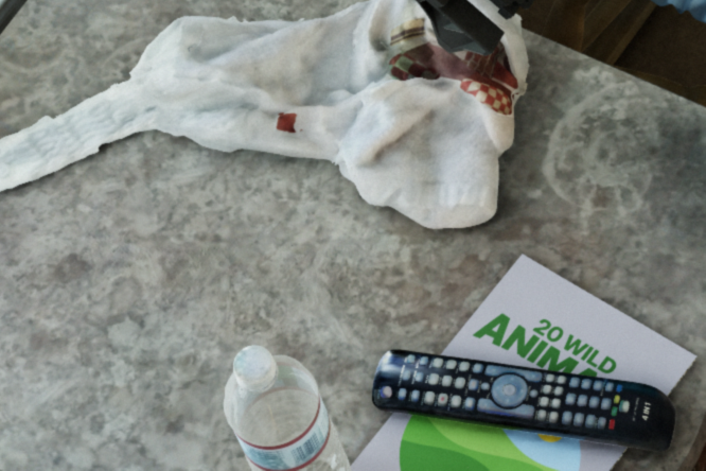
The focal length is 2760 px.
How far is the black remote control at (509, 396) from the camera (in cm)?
195.5
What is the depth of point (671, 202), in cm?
205.8
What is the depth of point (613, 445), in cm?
193.1
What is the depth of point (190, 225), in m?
2.097
